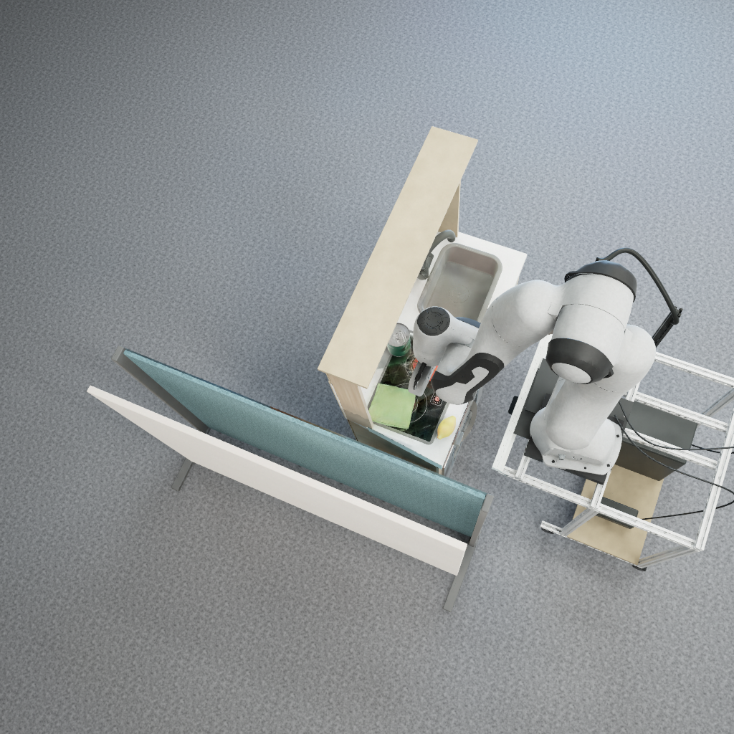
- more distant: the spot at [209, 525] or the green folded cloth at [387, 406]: spot at [209, 525]
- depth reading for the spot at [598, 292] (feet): 3.9
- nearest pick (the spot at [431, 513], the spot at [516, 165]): spot at [431, 513]
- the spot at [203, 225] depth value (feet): 9.5
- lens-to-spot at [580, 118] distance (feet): 9.5
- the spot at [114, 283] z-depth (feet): 9.4
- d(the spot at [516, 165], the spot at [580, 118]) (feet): 1.1
